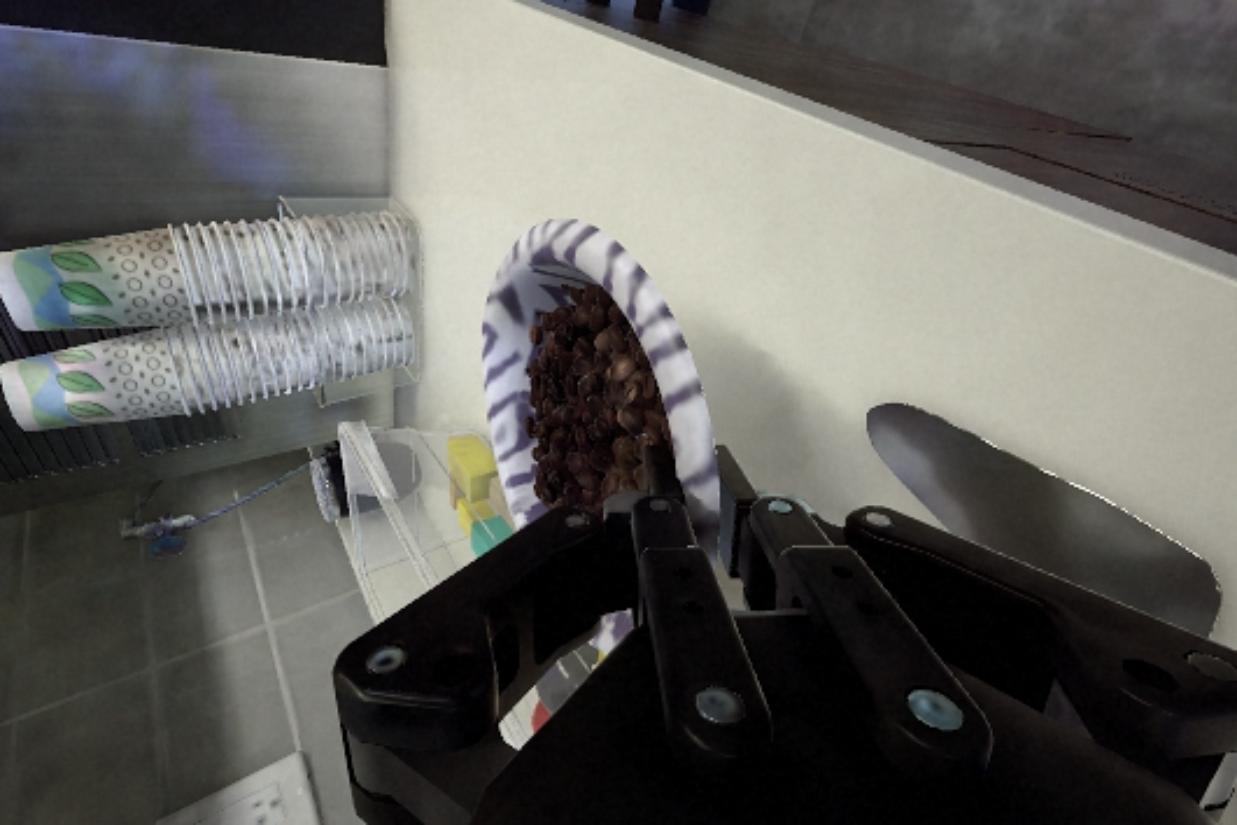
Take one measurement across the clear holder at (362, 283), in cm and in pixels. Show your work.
Real size ≈ 20.3 cm
Opposite edges: (344, 198), (381, 391)
Size in pixels = √((381 − 344)² + (391 − 198)²) = 197 px
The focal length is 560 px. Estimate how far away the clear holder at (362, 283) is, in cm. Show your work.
Distance = focal length × real size / size in pixels = 560 × 20.3 / 197 = 57.7 cm
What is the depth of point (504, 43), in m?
0.355
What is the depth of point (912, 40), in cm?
91.4
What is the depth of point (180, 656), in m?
0.576
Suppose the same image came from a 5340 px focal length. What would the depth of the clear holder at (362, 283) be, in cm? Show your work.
Distance = focal length × real size / size in pixels = 5340 × 20.3 / 197 = 550.3 cm
